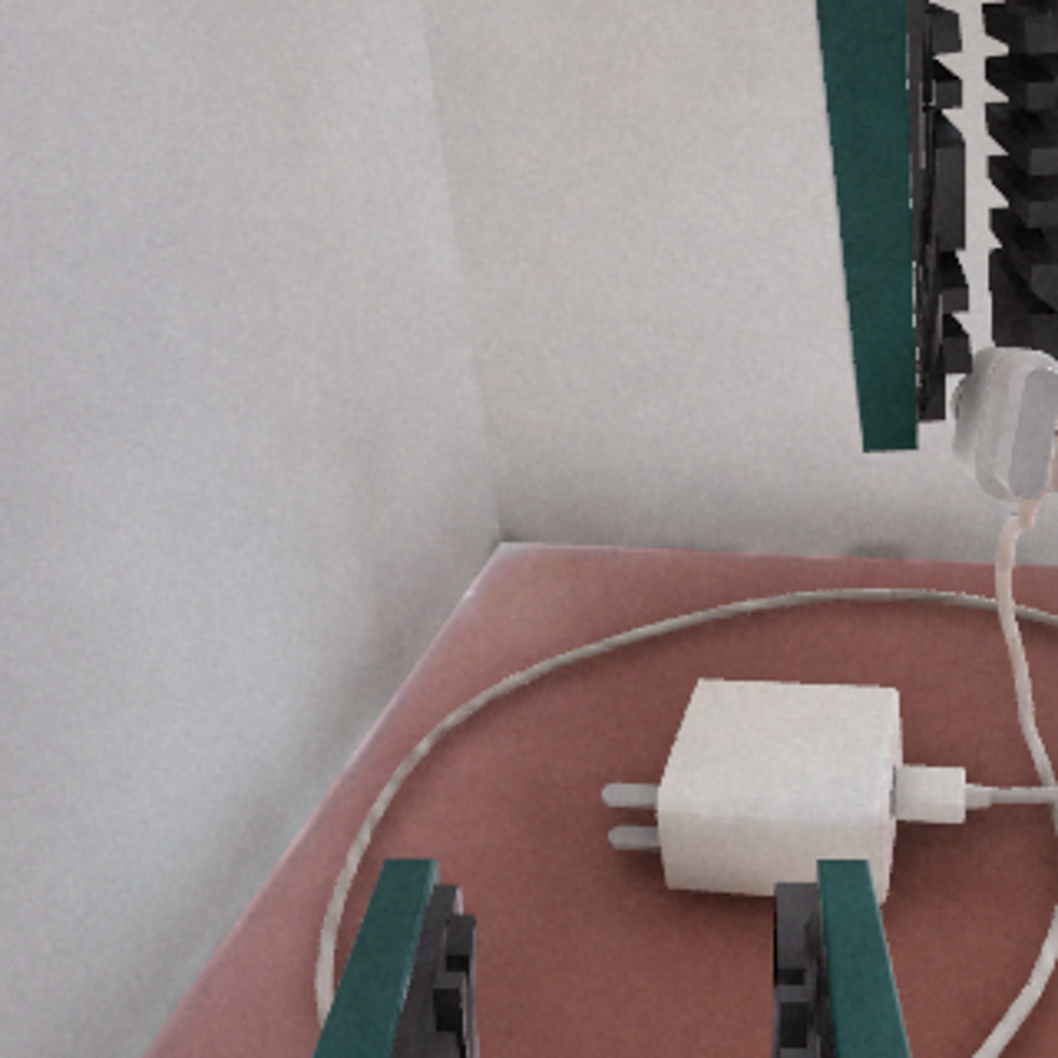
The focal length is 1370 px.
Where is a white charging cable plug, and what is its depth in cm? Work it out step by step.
Pixel: (950, 805)
Endpoints: (892, 795), (988, 795)
Apparent size = 988 - 892 = 96 px
Physical size: about 2.2 cm
Distance = focal length * physical size / apparent size = 1370 * 2.2 / 96 = 31.4 cm
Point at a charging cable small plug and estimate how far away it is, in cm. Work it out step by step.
Pixel: (996, 398)
Endpoints: (989, 495), (1015, 347)
Apparent size = sqrt((1015 - 989)^2 + (495 - 347)^2) = 150 px
Physical size: about 1.0 cm
Distance = focal length * physical size / apparent size = 1370 * 1.0 / 150 = 9.1 cm
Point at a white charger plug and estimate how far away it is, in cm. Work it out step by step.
Pixel: (778, 745)
Endpoints: (746, 892), (757, 681)
Apparent size = sqrt((757 - 746)^2 + (892 - 681)^2) = 211 px
Physical size: about 5.2 cm
Distance = focal length * physical size / apparent size = 1370 * 5.2 / 211 = 33.8 cm
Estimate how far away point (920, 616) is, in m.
0.421
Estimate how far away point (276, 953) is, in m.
0.313
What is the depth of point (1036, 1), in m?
0.099
